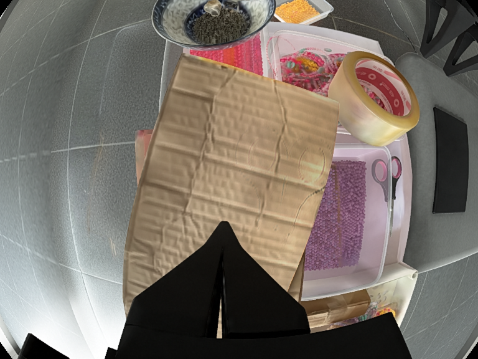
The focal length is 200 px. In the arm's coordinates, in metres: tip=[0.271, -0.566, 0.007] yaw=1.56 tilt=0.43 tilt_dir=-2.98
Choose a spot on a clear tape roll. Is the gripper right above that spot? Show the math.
Clear tape roll: at (368, 116)
Going straight down, the gripper lands at: (226, 224)
Error right in the image ≈ 0.119 m
Error up in the image ≈ 0.092 m
Image right, in the arm's axes = (cos(yaw), sin(yaw)) = (cos(1.56), sin(1.56)) = (0.011, 1.000)
Image up, in the arm's axes = (-sin(yaw), cos(yaw)) = (-1.000, 0.011)
Move = error right × image right + error up × image up = 0.119 × (0.011, 1.000) + 0.092 × (-1.000, 0.011) = (-0.091, 0.120) m
Target = tip + move = (0.271, -0.566) + (-0.091, 0.120) = (0.180, -0.446) m
Distance to move = √((-0.091)² + 0.120²) = 0.151 m
Lined up (within 0.02 m)? 0.151 ≥ 0.02, so no
